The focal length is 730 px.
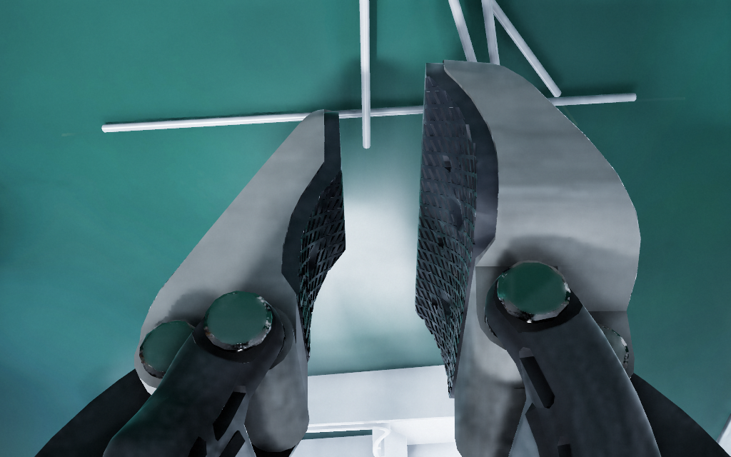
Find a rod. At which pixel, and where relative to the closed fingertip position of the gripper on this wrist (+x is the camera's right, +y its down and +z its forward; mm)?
(365, 21), offset (-3, -15, -8)

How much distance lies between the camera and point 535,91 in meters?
0.093

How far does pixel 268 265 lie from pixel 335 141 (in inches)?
0.98

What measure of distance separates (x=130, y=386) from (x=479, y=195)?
0.051 metres

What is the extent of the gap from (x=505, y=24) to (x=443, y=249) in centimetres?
4.2

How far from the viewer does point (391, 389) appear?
23.5 centimetres

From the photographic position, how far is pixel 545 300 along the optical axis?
0.079 m

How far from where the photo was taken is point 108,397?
0.307ft

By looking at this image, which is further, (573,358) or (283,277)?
(283,277)

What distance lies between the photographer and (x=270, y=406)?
9.5 cm

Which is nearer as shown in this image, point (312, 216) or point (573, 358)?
point (573, 358)

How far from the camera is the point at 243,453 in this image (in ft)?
0.273

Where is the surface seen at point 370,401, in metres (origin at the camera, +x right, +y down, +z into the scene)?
(0.001, 0.055, 0.234)

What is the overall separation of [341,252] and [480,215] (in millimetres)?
43

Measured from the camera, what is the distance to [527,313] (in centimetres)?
7.9

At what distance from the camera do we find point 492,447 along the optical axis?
4.14 inches

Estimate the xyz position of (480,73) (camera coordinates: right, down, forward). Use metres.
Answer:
(0.015, -0.020, 0.096)
